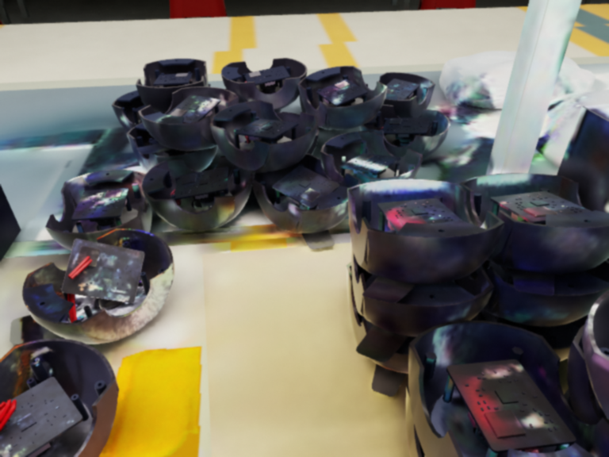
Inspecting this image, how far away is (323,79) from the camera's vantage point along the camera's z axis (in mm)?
587

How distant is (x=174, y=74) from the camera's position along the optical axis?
603 mm

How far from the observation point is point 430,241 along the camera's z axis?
248 millimetres

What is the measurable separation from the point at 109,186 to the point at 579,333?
1.368 ft

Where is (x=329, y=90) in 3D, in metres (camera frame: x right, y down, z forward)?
(0.029, -0.159, 0.556)

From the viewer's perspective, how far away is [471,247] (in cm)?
25.4

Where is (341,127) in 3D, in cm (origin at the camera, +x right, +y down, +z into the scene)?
(4.1, -11.1, 53.2)

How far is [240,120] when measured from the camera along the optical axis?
20.01 inches

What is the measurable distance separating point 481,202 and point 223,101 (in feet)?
1.05

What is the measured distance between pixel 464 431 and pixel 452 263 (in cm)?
8.5

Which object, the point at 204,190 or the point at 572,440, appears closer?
the point at 572,440

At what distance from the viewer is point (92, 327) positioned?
32.0 cm

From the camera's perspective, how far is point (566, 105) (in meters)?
0.59

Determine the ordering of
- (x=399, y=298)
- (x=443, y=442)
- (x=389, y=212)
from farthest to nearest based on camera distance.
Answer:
1. (x=389, y=212)
2. (x=399, y=298)
3. (x=443, y=442)

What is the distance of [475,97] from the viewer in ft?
2.17

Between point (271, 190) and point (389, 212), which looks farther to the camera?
point (271, 190)

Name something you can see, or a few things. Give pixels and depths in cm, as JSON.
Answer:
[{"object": "housing", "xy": [185, 189], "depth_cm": 46.0}]

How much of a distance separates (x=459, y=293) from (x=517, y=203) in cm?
8.0
